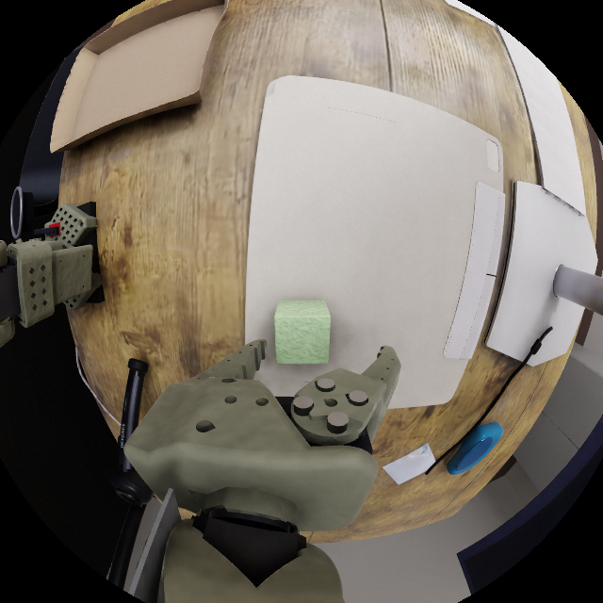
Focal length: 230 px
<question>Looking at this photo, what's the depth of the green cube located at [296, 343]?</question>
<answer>Around 142 mm.</answer>
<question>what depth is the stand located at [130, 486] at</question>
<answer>Around 124 mm.</answer>
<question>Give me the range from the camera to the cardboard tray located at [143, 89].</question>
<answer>Around 117 mm.</answer>
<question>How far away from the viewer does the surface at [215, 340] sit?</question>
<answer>Around 191 mm.</answer>
